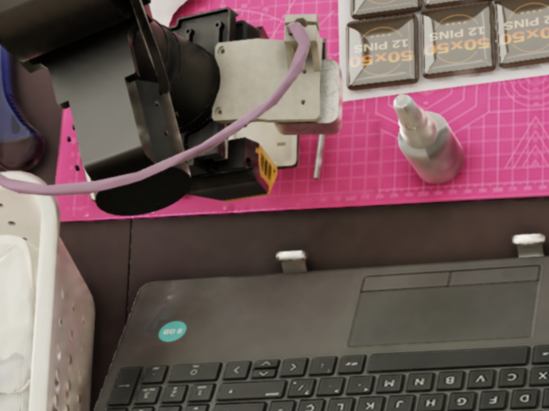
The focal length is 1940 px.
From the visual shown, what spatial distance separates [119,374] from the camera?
1.248 metres

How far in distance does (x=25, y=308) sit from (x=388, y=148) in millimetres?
266

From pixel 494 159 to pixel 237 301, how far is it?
193 mm

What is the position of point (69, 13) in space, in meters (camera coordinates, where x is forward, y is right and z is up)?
(1.065, -0.113, 0.106)

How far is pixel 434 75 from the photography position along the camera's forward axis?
129.9 centimetres

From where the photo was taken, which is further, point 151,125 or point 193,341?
point 193,341

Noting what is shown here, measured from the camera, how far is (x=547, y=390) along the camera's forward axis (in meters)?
1.138

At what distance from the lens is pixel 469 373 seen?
3.827 ft

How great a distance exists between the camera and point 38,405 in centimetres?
118.7

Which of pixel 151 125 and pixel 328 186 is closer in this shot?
pixel 151 125

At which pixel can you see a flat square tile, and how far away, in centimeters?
(381, 40), 131.7 centimeters

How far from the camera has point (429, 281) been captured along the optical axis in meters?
1.244

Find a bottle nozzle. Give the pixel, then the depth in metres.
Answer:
(405, 104), 1.189 metres

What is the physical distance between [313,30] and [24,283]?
0.824 feet

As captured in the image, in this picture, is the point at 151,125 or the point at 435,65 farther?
the point at 435,65

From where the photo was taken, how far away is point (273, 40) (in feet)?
3.901

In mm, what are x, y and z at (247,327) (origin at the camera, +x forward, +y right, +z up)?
(1254, -17, -79)

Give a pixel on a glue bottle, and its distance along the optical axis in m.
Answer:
(449,161), 1.258 m

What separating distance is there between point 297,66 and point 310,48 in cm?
7.1

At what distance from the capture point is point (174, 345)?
125.8 centimetres
